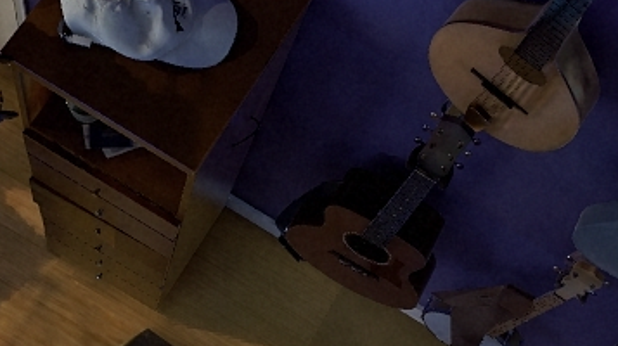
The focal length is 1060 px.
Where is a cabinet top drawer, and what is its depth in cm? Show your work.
Location: (66, 161)
Endpoints: (22, 137), (178, 232)
Apparent span = √((178 - 22)² + (232 - 137)²) = 183 px
Actual span ≈ 36.1 cm
Depth = focal length · actual span / apparent span = 1060 · 36.1 / 183 = 209.1 cm
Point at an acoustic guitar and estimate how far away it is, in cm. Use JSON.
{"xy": [386, 236], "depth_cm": 230.0}
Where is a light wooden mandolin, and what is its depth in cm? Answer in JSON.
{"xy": [506, 87], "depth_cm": 161.2}
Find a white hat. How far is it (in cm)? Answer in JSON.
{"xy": [108, 7], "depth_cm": 167.6}
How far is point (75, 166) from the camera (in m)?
2.091
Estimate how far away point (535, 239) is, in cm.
237.6
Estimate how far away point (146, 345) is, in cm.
306.1
